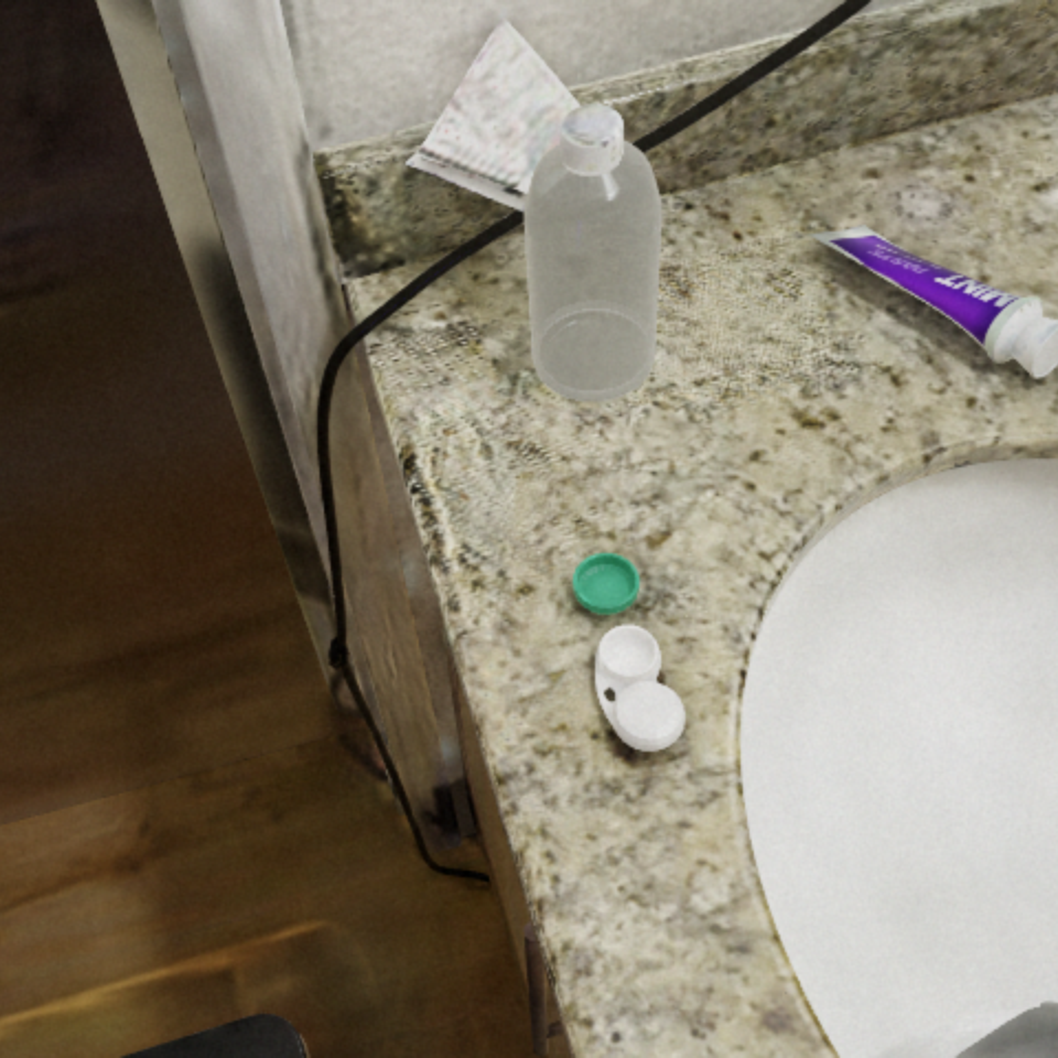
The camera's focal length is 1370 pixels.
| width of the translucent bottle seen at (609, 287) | 6.4 cm |
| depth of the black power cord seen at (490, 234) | 73.1 cm |
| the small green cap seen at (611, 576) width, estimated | 3.1 cm |
